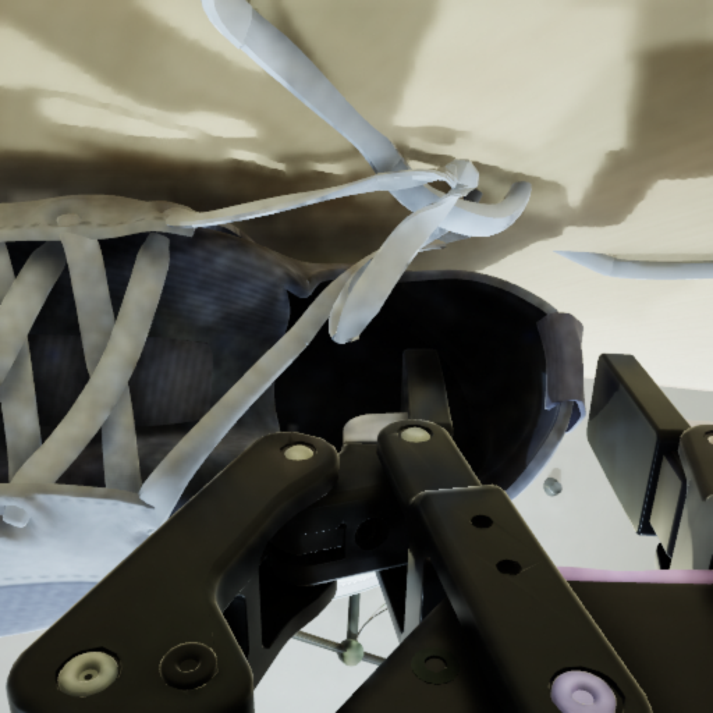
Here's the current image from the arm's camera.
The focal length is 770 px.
If you measured straight from the surface at (613, 180) to the surface at (9, 315) with a ruler, what would you get? Write numbers in words.

one hundred five millimetres

What's the camera depth reading for the surface at (673, 24)? Write numbers in words.

eighty-five millimetres

What distance is the surface at (685, 655) from the camera at? Write numbers in words.

eighty-three millimetres

Compute the depth of the surface at (646, 511) in camera coordinates. Write numbers in words.

one hundred thirty-six millimetres

Please determine how far apart the surface at (673, 24) and the surface at (646, 511) are. Write numbers in words.

eighty-three millimetres

How far from the surface at (222, 169) is the surface at (323, 535)? Write numbers in words.

sixty-six millimetres

For this image, determine the depth of the surface at (222, 169). Write numbers in words.

one hundred thirty-six millimetres

Range to the surface at (323, 535)? Write numbers in words.

one hundred eighteen millimetres

